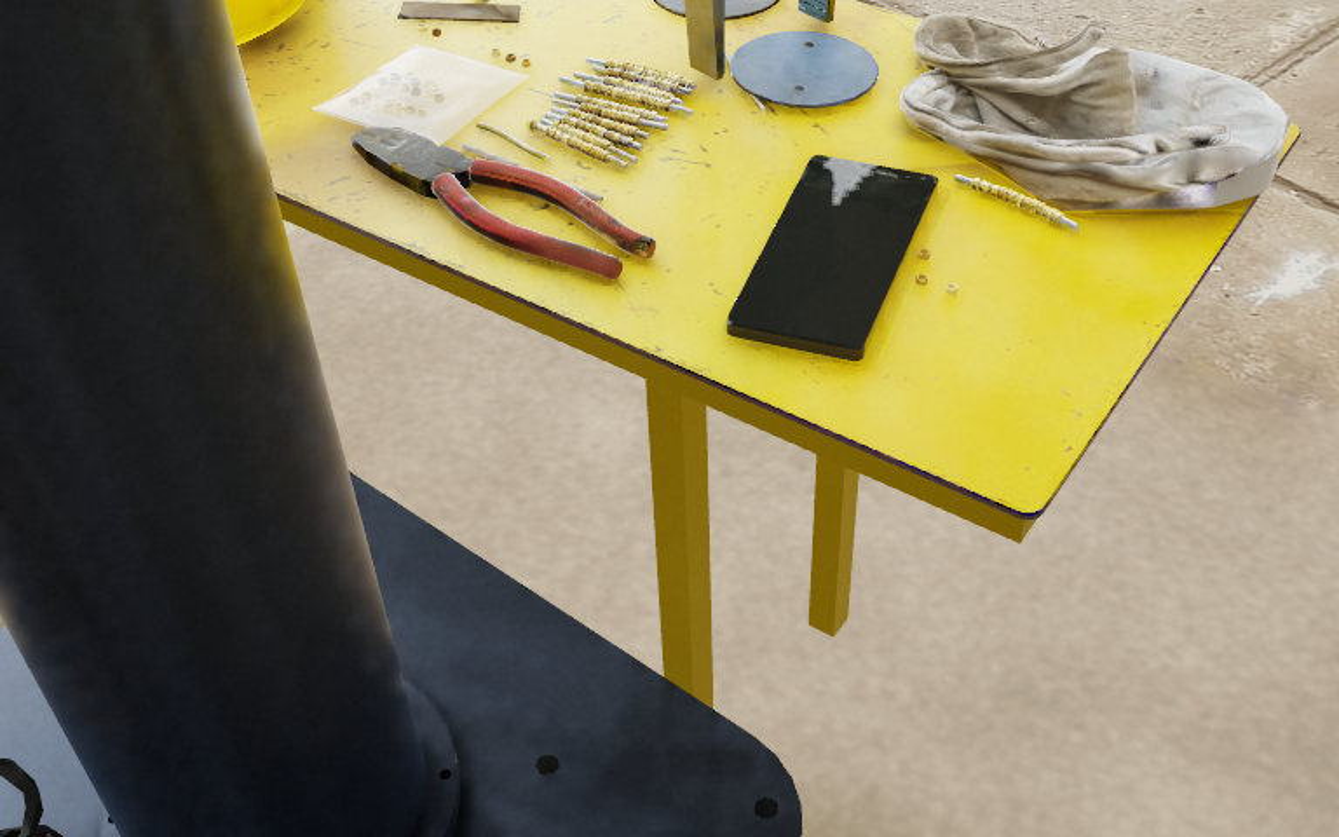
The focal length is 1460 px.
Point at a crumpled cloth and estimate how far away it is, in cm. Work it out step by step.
Location: (1019, 96)
Edge pixels: (913, 47), (1264, 191)
Span in the image = √((1264 − 913)² + (191 − 47)²) = 379 px
Actual span ≈ 21.8 cm
Distance = focal length × actual span / span in the image = 1460 × 21.8 / 379 = 84.0 cm
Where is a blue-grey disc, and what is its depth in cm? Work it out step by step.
Location: (780, 67)
Edge pixels: (730, 69), (878, 69)
Span in the image = 878 − 730 = 148 px
Actual span ≈ 8.7 cm
Distance = focal length × actual span / span in the image = 1460 × 8.7 / 148 = 85.8 cm
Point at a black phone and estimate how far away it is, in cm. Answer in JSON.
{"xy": [841, 292], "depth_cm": 69.8}
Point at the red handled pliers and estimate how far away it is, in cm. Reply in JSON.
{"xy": [405, 157], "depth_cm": 79.1}
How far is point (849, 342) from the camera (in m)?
0.671
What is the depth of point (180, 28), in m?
0.453
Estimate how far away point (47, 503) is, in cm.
51.9
